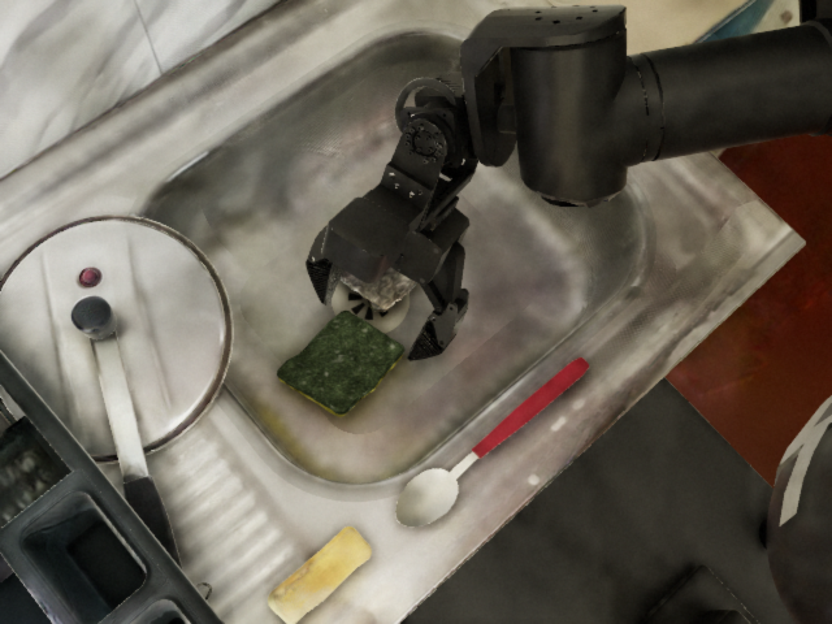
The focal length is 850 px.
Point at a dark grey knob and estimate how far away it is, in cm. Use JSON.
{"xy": [100, 311], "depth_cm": 64.4}
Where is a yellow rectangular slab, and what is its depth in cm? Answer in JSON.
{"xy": [323, 563], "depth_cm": 63.5}
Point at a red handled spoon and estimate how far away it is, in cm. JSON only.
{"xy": [434, 490], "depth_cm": 66.8}
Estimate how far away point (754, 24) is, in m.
0.97
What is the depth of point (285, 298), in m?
0.86
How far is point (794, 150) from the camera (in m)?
1.77
